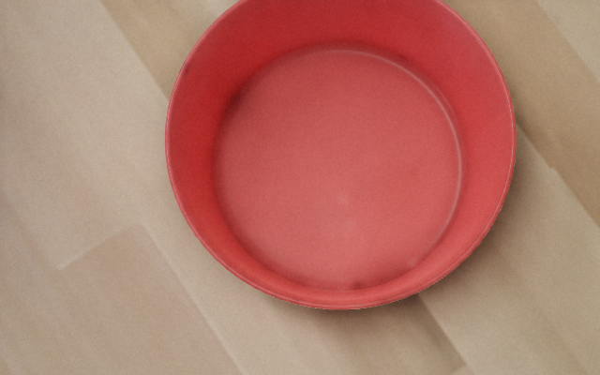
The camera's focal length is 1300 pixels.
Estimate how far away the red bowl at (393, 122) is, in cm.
43.8
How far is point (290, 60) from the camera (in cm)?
48.7
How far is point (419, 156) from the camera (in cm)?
47.7
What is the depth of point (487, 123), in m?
0.46
